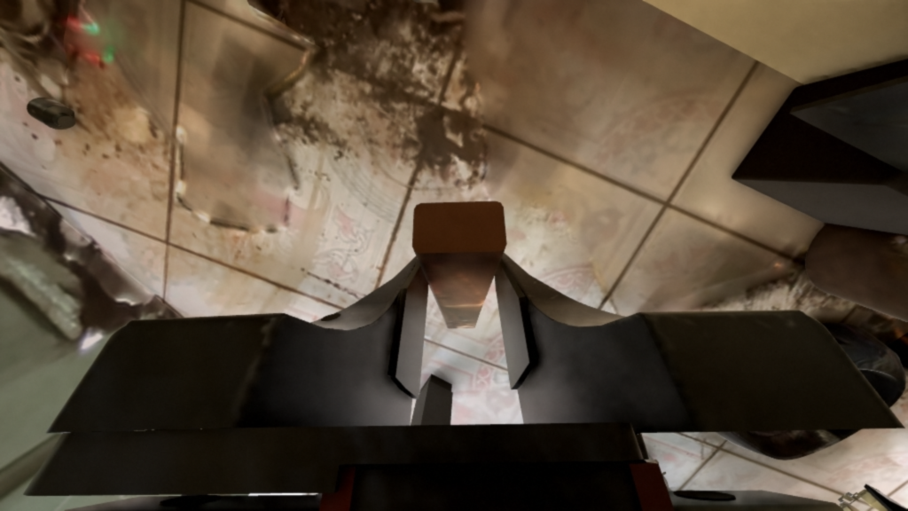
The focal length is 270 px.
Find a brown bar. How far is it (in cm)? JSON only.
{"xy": [449, 254], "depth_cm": 10.5}
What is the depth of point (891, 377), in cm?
34.1
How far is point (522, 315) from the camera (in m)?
0.085
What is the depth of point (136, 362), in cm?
3.0
